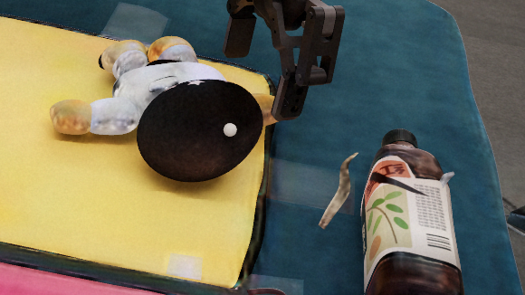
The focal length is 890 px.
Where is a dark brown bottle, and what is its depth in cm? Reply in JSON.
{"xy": [414, 259], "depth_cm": 55.2}
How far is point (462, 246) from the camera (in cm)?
66.1
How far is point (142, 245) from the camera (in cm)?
59.7
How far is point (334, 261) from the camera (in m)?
0.622
